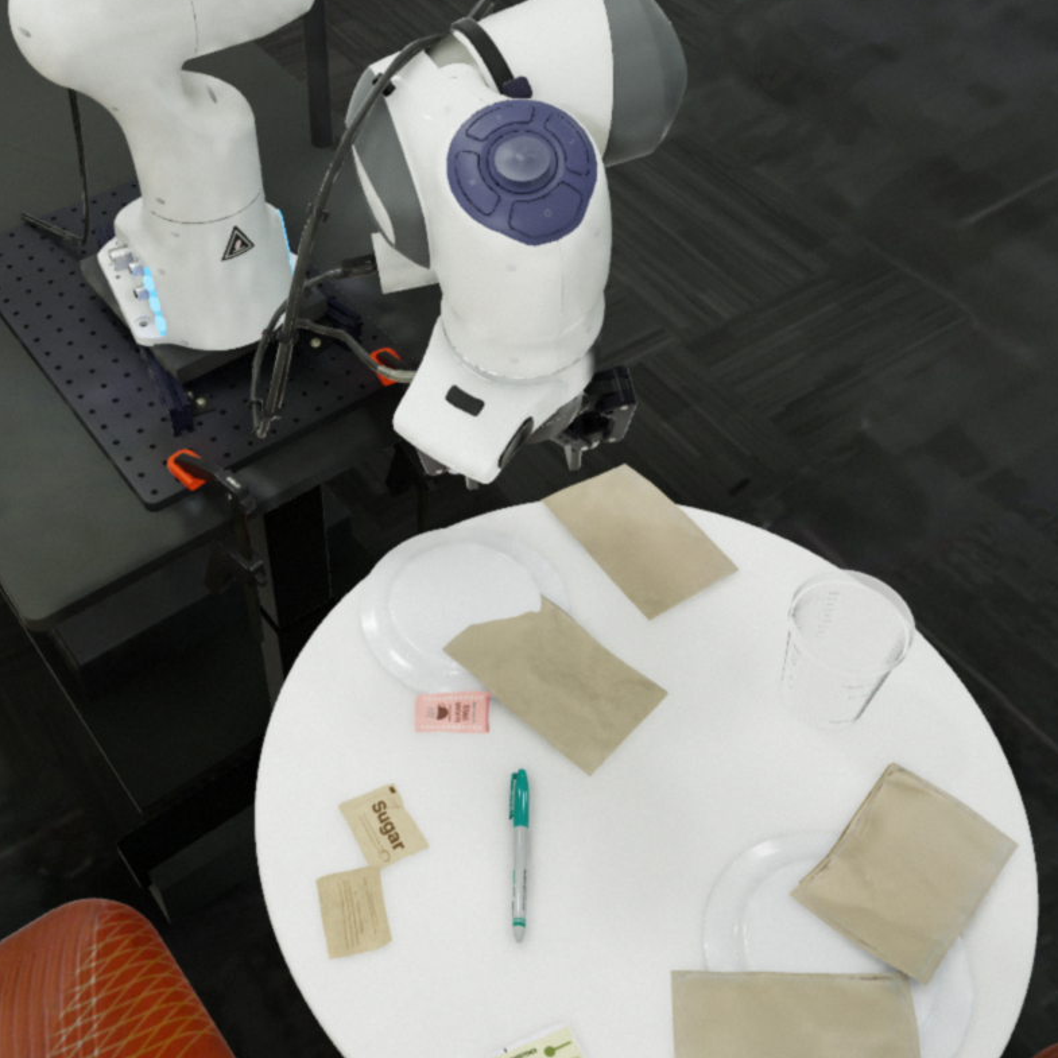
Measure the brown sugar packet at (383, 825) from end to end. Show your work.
Real size: about 6.1 cm
Edges: (366, 793), (401, 859)
Size in the image = sqrt((401 - 366)^2 + (859 - 793)^2) = 75 px
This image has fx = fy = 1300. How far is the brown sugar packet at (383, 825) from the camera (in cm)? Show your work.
Depth = focal length * real size / size in the image = 1300 * 6.1 / 75 = 105.7 cm
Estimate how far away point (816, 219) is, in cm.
266.6
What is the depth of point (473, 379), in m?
0.703
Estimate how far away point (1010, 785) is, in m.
1.034
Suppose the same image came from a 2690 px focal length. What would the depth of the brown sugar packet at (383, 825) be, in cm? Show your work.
Depth = focal length * real size / size in the image = 2690 * 6.1 / 75 = 218.8 cm
